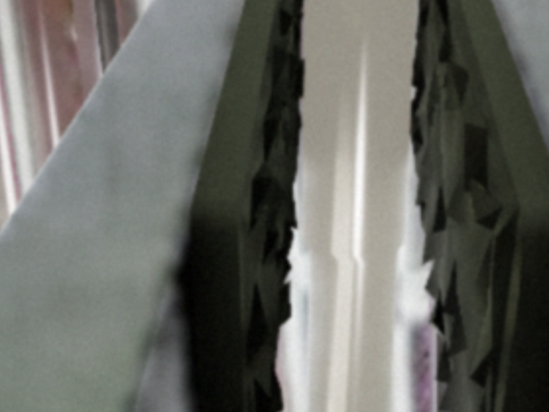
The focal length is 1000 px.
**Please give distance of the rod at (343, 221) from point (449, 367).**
approximately 2.8 cm

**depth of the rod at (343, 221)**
approximately 8.8 cm

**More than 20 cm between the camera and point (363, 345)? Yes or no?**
no

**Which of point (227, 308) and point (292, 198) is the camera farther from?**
point (292, 198)

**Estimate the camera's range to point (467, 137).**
approximately 5.0 cm

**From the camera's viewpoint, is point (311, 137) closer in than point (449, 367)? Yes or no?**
no

